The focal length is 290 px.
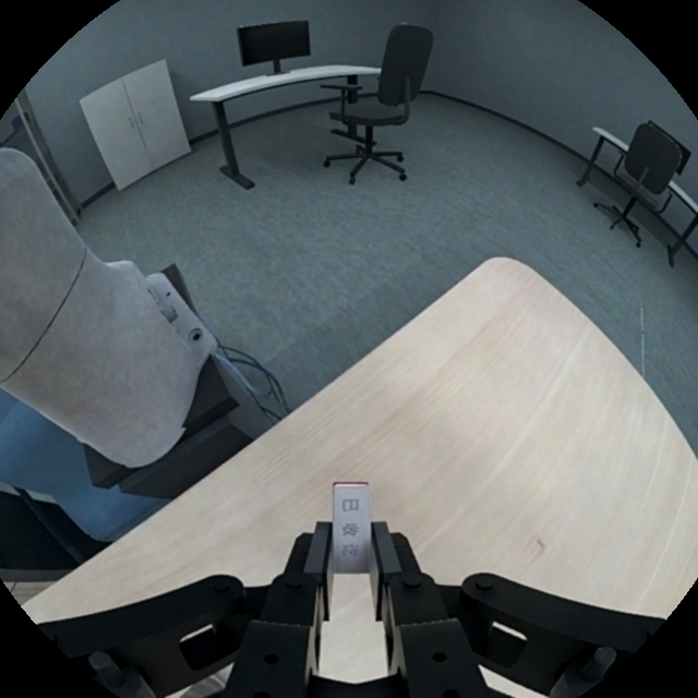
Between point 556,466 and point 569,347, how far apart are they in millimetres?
138

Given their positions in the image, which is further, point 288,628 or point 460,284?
point 460,284

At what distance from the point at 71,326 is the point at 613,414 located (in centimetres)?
45.9

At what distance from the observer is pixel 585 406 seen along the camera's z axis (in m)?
0.223

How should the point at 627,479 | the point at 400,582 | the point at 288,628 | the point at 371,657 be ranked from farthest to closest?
1. the point at 627,479
2. the point at 371,657
3. the point at 400,582
4. the point at 288,628

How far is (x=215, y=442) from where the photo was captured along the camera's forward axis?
0.761 feet

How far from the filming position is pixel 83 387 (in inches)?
4.60

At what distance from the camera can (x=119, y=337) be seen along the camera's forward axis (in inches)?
5.48

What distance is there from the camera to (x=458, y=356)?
0.254 metres

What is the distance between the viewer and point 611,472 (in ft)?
0.606

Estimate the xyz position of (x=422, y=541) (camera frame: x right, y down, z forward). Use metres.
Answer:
(0.055, 0.143, 0.176)

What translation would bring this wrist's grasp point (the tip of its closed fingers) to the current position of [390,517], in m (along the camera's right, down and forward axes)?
(0.030, 0.048, 0.096)

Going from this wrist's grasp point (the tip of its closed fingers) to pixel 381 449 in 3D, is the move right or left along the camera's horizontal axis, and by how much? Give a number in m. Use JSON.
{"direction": "right", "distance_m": 0.024}

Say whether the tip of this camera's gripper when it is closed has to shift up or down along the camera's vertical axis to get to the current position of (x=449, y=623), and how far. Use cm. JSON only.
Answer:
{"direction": "up", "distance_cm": 2.3}

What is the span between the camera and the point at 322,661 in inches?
4.87

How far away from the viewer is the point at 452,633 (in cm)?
3.2

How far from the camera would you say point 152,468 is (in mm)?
201

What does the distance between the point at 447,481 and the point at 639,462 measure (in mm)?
248

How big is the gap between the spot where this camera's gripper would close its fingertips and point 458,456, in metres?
0.146

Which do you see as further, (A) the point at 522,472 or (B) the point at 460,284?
(B) the point at 460,284

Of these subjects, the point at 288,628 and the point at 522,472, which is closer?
the point at 288,628

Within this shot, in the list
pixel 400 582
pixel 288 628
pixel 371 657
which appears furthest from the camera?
pixel 371 657

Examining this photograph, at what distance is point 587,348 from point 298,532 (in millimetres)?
353

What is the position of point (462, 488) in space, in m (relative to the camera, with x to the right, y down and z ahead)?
(0.089, 0.109, 0.195)

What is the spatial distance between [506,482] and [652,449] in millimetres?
231

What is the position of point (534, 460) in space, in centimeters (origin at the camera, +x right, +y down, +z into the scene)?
(16.2, 9.8, 20.1)

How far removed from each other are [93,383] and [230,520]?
5.57 inches
